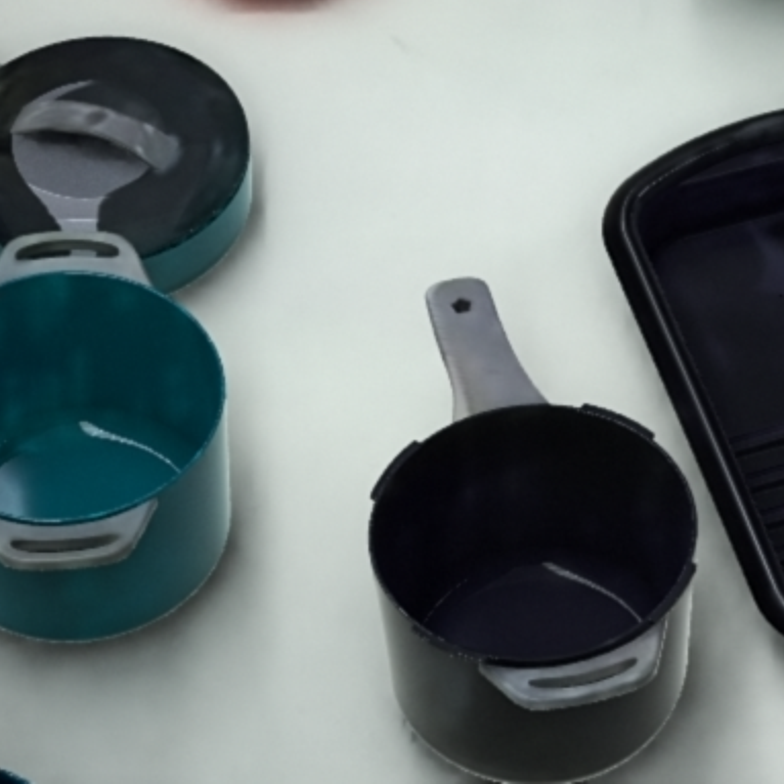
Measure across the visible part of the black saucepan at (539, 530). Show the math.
True span ≈ 11.4 cm
Opposite edges: (368, 530), (698, 530)
Span in pixels = 698 - 368 = 330 px
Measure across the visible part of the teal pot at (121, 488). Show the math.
True span ≈ 14.8 cm
Opposite edges: (57, 231), (73, 642)
Span in pixels = √((73 - 57)² + (642 - 231)²) = 411 px
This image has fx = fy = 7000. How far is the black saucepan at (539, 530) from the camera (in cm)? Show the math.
Distance from the camera = focal length · true span / span in pixels = 7000 · 11.4 / 330 = 241.8 cm
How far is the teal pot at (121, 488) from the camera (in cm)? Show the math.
Distance from the camera = focal length · true span / span in pixels = 7000 · 14.8 / 411 = 252.1 cm
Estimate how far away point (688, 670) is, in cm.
248.5
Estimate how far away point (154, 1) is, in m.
2.690
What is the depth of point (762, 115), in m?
2.616
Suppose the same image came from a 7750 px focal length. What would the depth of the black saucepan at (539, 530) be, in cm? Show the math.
Distance from the camera = focal length · true span / span in pixels = 7750 · 11.4 / 330 = 267.7 cm
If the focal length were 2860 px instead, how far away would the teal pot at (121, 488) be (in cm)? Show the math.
Distance from the camera = focal length · true span / span in pixels = 2860 · 14.8 / 411 = 103.0 cm
